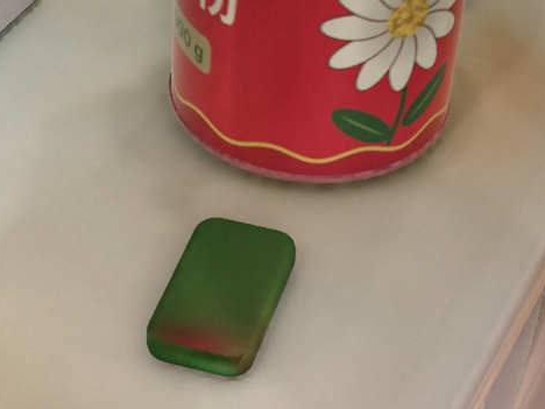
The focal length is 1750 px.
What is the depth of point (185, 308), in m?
0.693
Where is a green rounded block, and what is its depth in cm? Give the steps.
Location: (217, 290)
Endpoints: (172, 275), (272, 317)
Size in the image = sqrt((272 - 172)**2 + (317 - 275)**2) = 108 px
Real size ~ 4.4 cm
Depth = focal length * real size / size in the image = 1750 * 4.4 / 108 = 71.3 cm
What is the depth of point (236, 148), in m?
0.771
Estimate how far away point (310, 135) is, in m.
0.753
